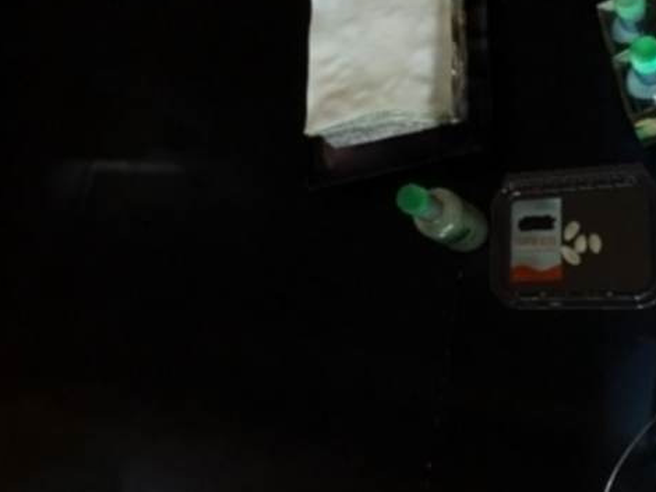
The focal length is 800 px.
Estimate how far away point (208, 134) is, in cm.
100.3
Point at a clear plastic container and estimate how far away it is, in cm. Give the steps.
Position in the image: (539, 196)
Endpoints: (579, 167), (579, 308)
Apparent size = 308 - 167 = 141 px
True size: about 13.9 cm
Distance from the camera = focal length * true size / apparent size = 800 * 13.9 / 141 = 78.9 cm
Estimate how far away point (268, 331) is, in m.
0.900
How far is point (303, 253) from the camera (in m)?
0.907
